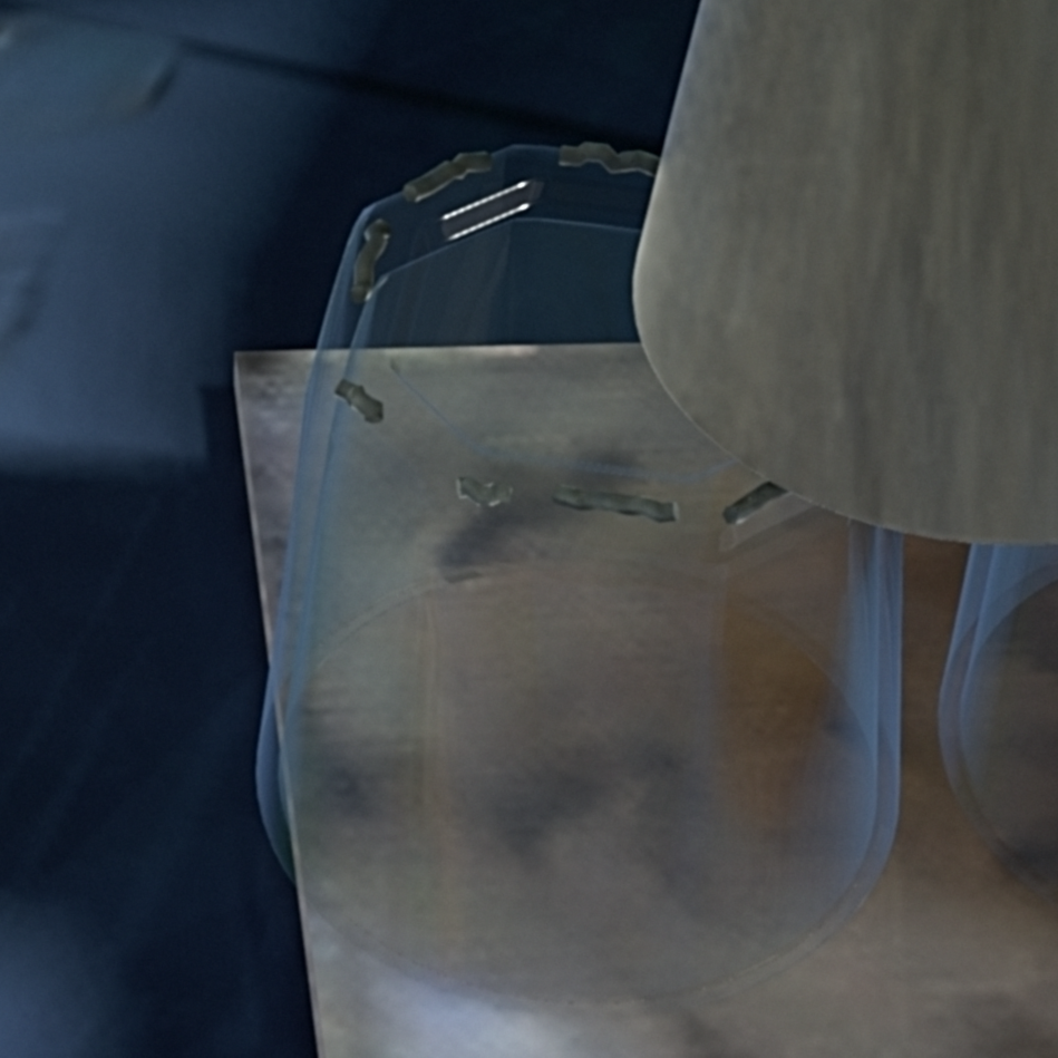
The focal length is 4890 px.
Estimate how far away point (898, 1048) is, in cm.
53.5
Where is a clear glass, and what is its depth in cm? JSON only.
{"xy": [605, 782], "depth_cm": 51.4}
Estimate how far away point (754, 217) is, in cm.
48.6
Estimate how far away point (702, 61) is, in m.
0.492
